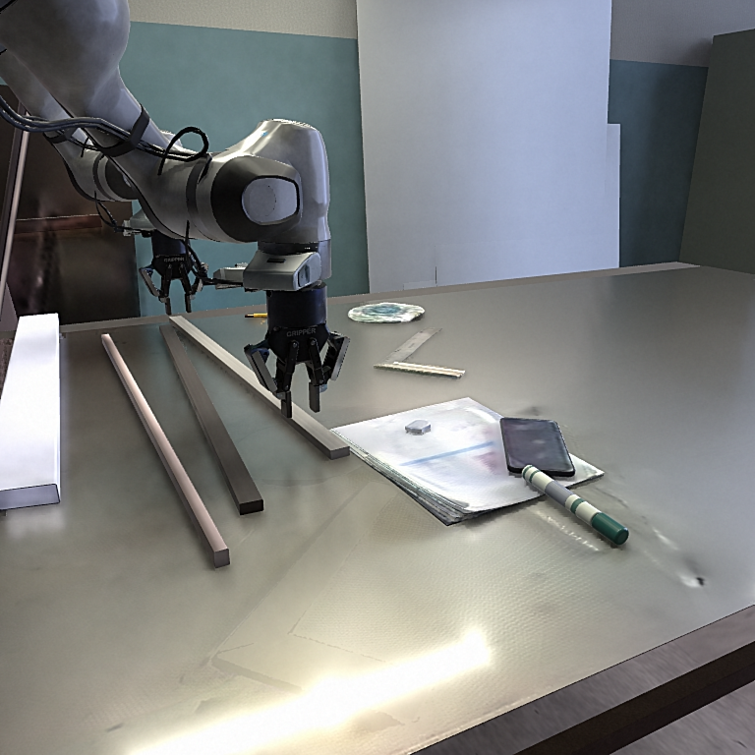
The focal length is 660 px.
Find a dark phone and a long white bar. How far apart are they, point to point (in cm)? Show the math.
Dark phone: pixel (533, 434), depth ≈ 86.5 cm
Long white bar: pixel (35, 482), depth ≈ 71.2 cm
Difference across the image ≈ 57.8 cm
Depth difference = 86.5 - 71.2 = 15.3 cm
Distance = √(difference across the image² + depth difference²) = √(57.8² + 15.3²) = 59.8 cm
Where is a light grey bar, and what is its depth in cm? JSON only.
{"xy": [339, 448], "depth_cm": 82.0}
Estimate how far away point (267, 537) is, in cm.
65.7
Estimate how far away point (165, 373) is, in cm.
113.6
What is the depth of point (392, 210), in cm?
253.6
